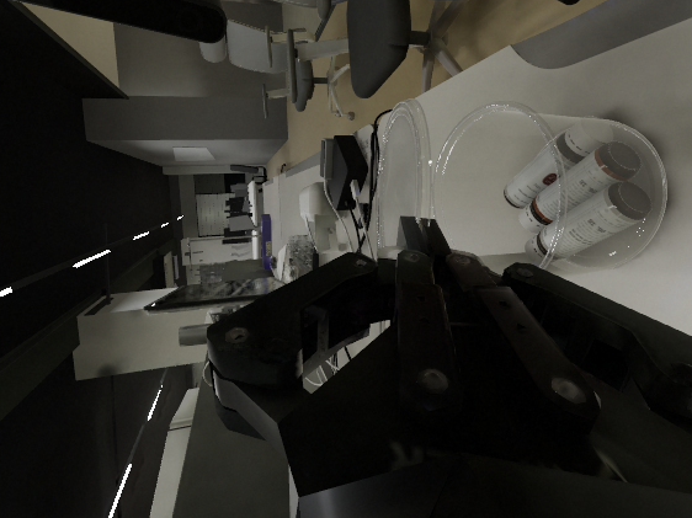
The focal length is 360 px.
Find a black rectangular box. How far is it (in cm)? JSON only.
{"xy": [344, 148], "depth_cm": 66.9}
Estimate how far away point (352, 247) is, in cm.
75.1
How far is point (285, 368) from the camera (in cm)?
8.0
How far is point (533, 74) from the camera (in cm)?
27.7
